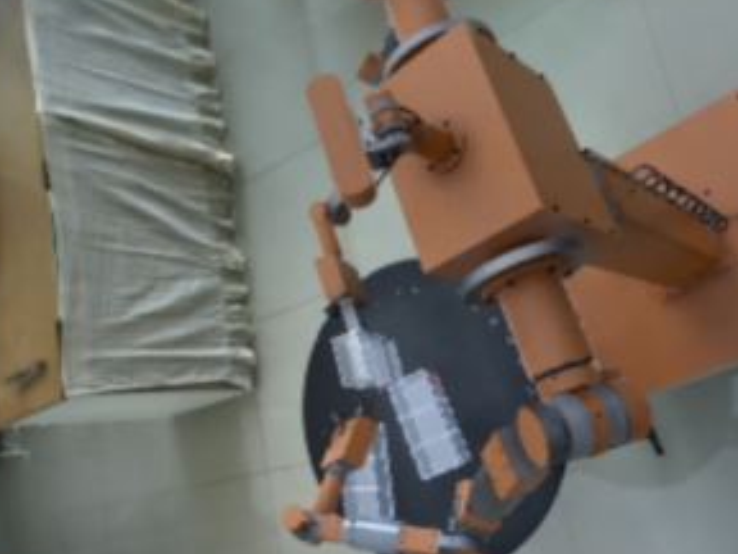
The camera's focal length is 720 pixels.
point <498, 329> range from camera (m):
1.50
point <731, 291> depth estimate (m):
1.65
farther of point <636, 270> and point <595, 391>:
point <636, 270>
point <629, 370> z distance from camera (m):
1.77
